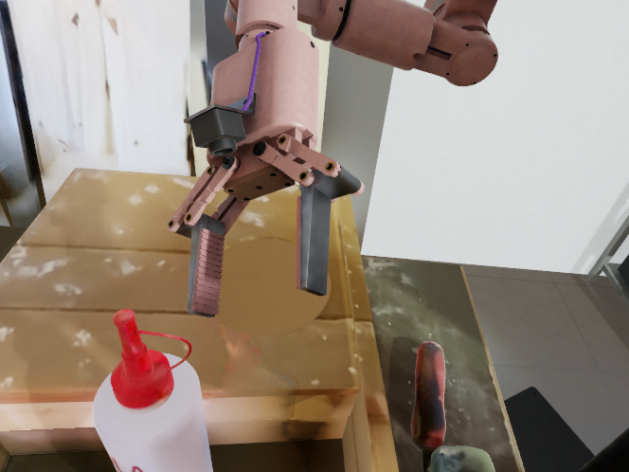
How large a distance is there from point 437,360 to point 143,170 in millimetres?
934

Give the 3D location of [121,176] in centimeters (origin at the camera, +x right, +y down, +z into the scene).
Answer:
(-22.8, -7.1, 53.4)

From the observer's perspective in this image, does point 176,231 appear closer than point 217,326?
Yes

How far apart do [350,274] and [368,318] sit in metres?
0.057

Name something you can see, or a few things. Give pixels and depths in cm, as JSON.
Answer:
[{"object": "chisel", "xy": [432, 371], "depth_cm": 46.1}]

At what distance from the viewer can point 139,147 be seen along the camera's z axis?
1108 mm

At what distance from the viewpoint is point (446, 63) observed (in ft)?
1.608

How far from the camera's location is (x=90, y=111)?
1.064 meters

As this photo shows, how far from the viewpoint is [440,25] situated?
0.455 metres

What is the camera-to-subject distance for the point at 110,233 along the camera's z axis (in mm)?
456

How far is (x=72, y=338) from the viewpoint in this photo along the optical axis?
359 mm

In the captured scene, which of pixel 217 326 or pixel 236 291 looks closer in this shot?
pixel 217 326

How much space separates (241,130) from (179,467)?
220mm

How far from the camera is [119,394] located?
0.809ft

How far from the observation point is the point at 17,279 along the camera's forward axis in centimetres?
40.1

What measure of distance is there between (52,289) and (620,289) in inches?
77.04

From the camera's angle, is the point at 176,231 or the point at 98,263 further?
the point at 98,263

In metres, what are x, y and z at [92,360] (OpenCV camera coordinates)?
(-0.168, 0.095, 0.346)
